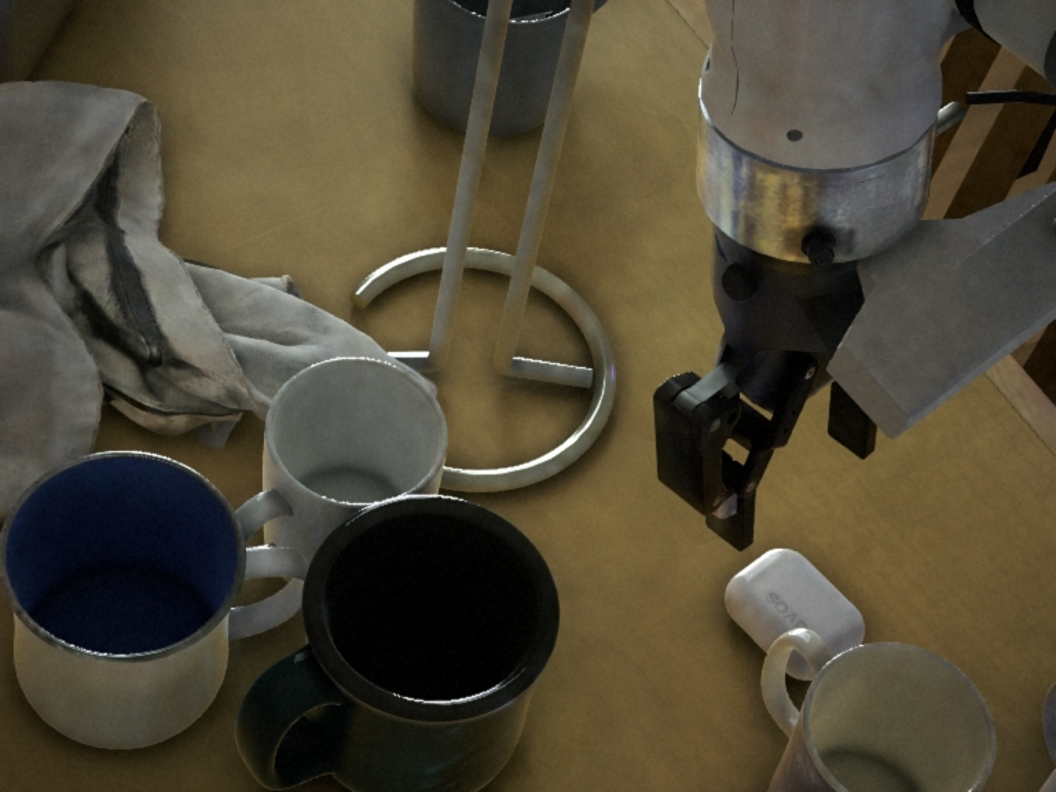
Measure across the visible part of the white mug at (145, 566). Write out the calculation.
Real size ≈ 11.8 cm
Endpoints: (26, 696), (218, 489)
Apparent size = √((218 - 26)² + (696 - 489)²) = 282 px
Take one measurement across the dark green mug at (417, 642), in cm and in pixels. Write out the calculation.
Real size ≈ 13.0 cm
Endpoints: (347, 787), (484, 507)
Apparent size = √((484 - 347)² + (787 - 507)²) = 312 px
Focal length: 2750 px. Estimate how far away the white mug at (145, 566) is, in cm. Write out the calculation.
Distance = focal length · real size / apparent size = 2750 · 11.8 / 282 = 115.1 cm
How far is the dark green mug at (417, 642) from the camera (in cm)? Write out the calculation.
Distance = focal length · real size / apparent size = 2750 · 13.0 / 312 = 114.6 cm
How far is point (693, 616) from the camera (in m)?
1.215
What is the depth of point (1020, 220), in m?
1.011
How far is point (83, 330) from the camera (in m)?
1.225
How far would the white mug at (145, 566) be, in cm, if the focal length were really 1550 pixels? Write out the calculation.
Distance = focal length · real size / apparent size = 1550 · 11.8 / 282 = 64.9 cm
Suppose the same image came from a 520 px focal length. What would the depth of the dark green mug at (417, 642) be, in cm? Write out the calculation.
Distance = focal length · real size / apparent size = 520 · 13.0 / 312 = 21.7 cm
